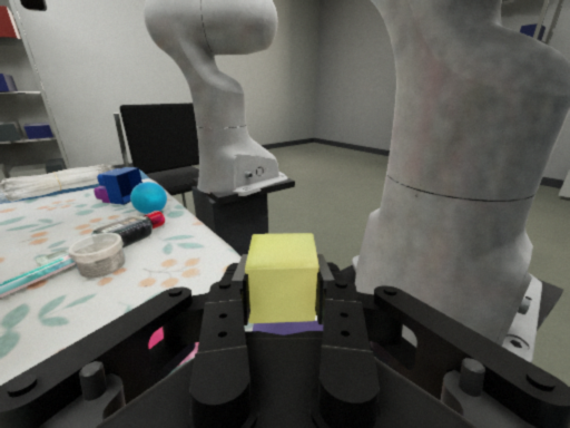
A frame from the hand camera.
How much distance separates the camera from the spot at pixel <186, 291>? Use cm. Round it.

about 11 centimeters

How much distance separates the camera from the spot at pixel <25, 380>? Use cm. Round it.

about 6 centimeters

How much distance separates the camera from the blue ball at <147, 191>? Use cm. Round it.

about 49 centimeters

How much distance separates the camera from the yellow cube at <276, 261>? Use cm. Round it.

about 13 centimeters

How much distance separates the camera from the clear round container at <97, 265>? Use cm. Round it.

about 34 centimeters

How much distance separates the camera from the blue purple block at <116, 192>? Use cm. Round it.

about 56 centimeters

